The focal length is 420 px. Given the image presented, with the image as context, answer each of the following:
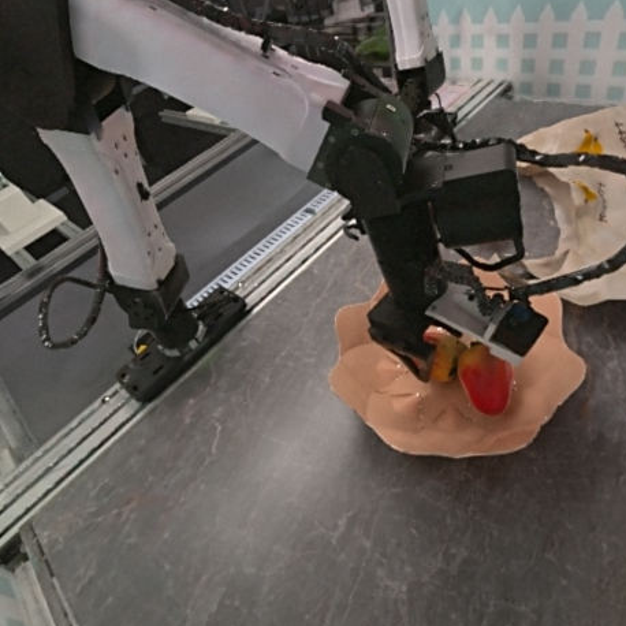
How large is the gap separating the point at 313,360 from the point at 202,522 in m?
0.219

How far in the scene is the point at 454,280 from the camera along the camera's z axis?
0.334m

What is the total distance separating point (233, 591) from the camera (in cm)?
41.1

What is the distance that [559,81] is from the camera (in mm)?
861

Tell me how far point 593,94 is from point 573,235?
19.86 inches

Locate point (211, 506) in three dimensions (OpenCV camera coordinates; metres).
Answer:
(-0.104, 0.199, 0.469)

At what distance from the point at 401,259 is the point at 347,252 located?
13.06 inches

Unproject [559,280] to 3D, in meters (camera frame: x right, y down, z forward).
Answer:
(0.188, -0.028, 0.309)

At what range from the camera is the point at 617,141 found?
56.6 centimetres

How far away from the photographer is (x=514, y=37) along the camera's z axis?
0.862 metres

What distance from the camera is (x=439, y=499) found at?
40.6cm

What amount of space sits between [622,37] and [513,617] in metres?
0.960

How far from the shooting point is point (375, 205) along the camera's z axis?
12.24 inches

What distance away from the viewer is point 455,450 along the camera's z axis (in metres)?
0.385

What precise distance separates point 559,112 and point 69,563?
103.9cm

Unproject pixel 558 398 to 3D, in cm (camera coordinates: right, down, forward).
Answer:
(22.6, 7.2, 37.9)

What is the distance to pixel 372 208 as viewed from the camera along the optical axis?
0.313m
